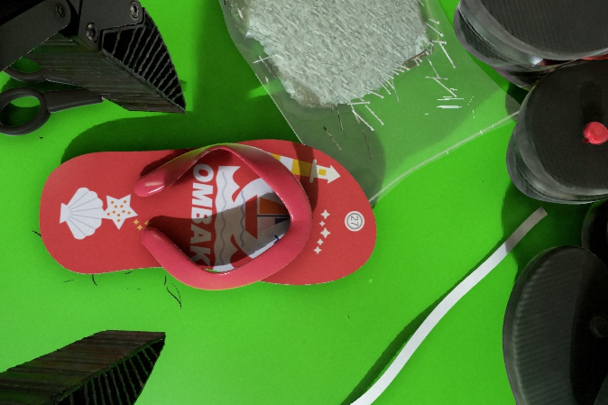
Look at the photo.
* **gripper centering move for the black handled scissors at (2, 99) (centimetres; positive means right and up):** [-9.5, +6.1]
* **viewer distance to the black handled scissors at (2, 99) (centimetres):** 22.1
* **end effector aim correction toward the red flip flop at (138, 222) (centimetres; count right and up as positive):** [-2.7, -0.2]
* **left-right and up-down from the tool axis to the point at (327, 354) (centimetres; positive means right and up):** [+6.7, -7.7]
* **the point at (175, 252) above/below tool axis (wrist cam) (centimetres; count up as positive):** -1.6
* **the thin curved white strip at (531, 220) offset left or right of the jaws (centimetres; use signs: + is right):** +20.2
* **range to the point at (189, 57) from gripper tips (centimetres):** 10.8
